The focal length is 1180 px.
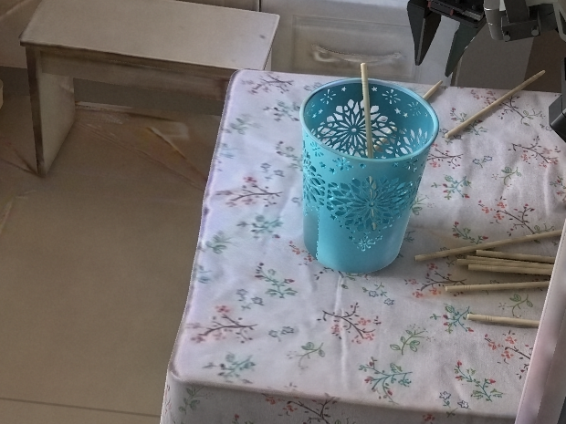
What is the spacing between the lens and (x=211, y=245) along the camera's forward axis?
118.9 centimetres

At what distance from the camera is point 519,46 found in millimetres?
1854

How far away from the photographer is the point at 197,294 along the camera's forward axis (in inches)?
44.61

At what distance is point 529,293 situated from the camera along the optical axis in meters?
1.17

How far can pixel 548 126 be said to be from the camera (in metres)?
1.37

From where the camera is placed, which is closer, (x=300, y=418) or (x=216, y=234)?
(x=300, y=418)

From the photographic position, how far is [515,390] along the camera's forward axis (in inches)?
41.89

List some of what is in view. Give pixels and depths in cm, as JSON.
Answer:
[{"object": "chopstick", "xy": [424, 257], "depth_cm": 119.1}, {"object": "teal perforated utensil cup", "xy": [349, 212], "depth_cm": 111.4}, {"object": "small stool", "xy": [142, 43], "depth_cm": 174.8}]

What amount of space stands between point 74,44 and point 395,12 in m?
0.50

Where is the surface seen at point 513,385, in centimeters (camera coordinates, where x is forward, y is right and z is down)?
(107.0, 20.8, 15.6)

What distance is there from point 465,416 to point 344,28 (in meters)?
0.95

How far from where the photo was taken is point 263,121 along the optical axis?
1.35 m

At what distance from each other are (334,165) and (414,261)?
16.9 cm

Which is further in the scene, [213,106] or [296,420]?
[213,106]

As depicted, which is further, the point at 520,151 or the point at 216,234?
the point at 520,151

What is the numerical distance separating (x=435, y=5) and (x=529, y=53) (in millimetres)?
568

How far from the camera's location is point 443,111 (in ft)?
4.54

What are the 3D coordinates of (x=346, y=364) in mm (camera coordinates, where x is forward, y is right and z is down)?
(1077, 58, 139)
